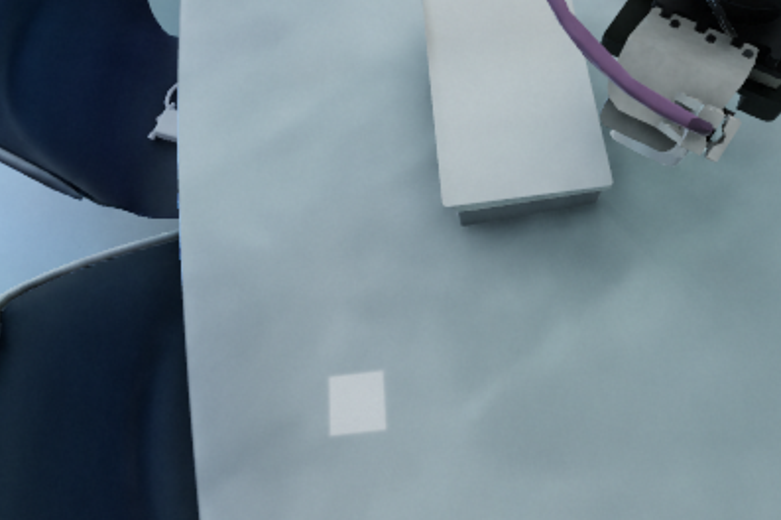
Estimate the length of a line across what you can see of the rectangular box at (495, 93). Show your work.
Real size ≈ 14.2 cm
Endpoints: (433, 104), (589, 77)
Apparent size = √((589 − 433)² + (104 − 77)²) = 158 px
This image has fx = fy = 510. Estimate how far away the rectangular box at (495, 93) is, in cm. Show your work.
Distance from the camera = focal length × real size ÷ apparent size = 510 × 14.2 ÷ 158 = 45.8 cm
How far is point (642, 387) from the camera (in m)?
0.431
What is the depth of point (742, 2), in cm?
26.4
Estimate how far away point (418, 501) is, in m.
0.417
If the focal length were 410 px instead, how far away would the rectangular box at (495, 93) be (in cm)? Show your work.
Distance from the camera = focal length × real size ÷ apparent size = 410 × 14.2 ÷ 158 = 36.8 cm
